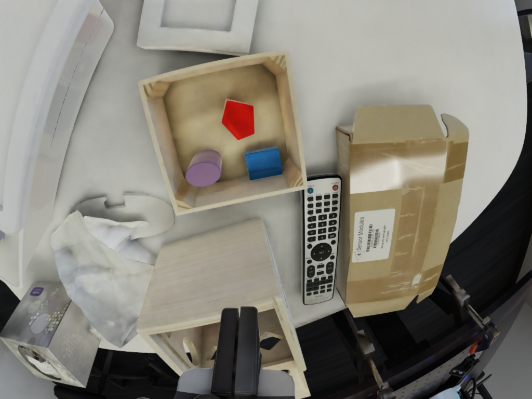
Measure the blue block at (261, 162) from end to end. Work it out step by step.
Physical span ≈ 3.7 cm
Endpoints: (246, 166), (280, 159)
Span in pixels = √((280 − 246)² + (166 − 159)²) = 35 px
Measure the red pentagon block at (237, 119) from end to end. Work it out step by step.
Physical span ≈ 3.6 cm
Endpoints: (237, 100), (238, 140)
Span in pixels = √((238 − 237)² + (140 − 100)²) = 40 px
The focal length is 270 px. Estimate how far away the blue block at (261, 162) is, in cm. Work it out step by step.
Depth = focal length × physical span ÷ span in pixels = 270 × 3.7 ÷ 35 = 28.5 cm
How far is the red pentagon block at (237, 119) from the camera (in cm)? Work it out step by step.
Depth = focal length × physical span ÷ span in pixels = 270 × 3.6 ÷ 40 = 24.3 cm
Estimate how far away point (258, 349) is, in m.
0.08
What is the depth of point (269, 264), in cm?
24.6
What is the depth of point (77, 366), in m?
0.27
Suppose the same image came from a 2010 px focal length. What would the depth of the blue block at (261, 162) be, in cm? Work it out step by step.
Depth = focal length × physical span ÷ span in pixels = 2010 × 3.7 ÷ 35 = 212.5 cm
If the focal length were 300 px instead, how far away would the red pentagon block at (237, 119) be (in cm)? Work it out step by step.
Depth = focal length × physical span ÷ span in pixels = 300 × 3.6 ÷ 40 = 27.0 cm
